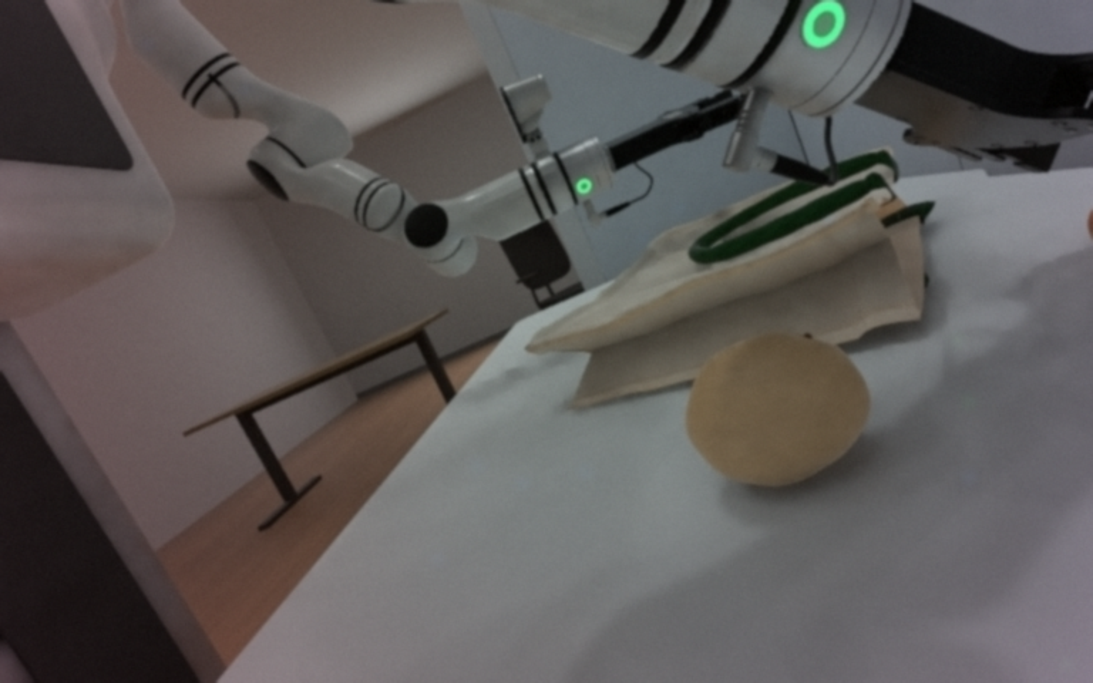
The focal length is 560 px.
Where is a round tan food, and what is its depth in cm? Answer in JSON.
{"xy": [774, 404], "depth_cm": 18.0}
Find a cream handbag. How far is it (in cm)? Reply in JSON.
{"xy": [719, 252], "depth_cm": 42.0}
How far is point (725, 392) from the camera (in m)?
0.193
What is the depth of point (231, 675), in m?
0.250
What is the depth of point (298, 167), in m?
0.603
